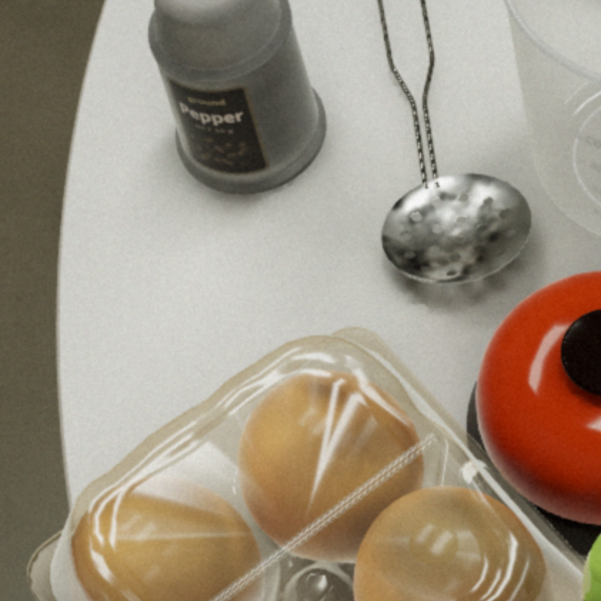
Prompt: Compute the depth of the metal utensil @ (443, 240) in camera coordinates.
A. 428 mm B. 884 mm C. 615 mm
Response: A

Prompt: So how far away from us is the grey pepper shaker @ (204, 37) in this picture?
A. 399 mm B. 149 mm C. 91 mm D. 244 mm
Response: A

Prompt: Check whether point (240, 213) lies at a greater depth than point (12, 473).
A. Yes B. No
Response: B

